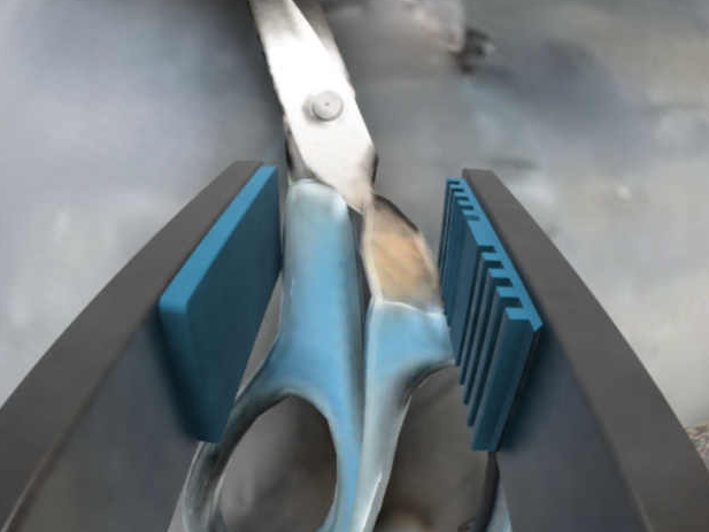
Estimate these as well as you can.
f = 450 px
- does the blue handled scissors at (316, 91) sit further than 60 mm away from the lens
[A] Yes [B] No
- [A] Yes
- Can you tell how far point (137, 328) is from the camera?
[A] 127 mm [B] 37 mm [C] 84 mm [D] 56 mm
- [B] 37 mm
- How far apart are the blue handled scissors at (316, 91) and point (615, 136) in real space, point to point?
[A] 382 mm [B] 179 mm [C] 813 mm [D] 84 mm
- [D] 84 mm
- need distance point (151, 180) to point (619, 15)
[A] 476 mm [B] 263 mm [C] 146 mm [D] 81 mm
- [C] 146 mm
- Is the separation between point (114, 440) and the camera under 20 mm?
[A] Yes [B] No
- [B] No
